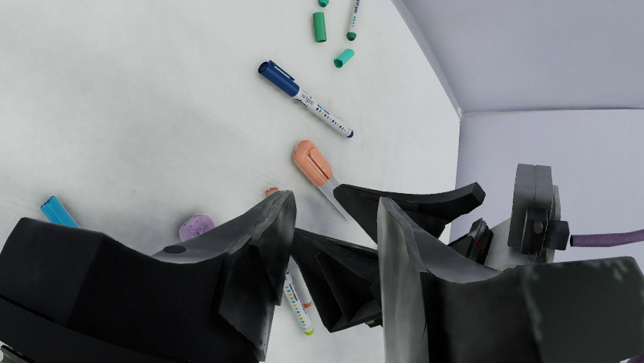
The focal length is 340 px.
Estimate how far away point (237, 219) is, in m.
0.10
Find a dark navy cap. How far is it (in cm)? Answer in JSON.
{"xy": [278, 79], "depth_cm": 28.3}
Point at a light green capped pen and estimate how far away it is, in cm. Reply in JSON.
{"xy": [293, 297], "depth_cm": 29.5}
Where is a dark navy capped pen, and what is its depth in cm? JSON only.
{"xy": [336, 123], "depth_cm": 35.6}
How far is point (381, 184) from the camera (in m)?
0.46
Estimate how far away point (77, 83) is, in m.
0.16
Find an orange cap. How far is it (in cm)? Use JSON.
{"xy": [311, 154], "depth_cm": 30.6}
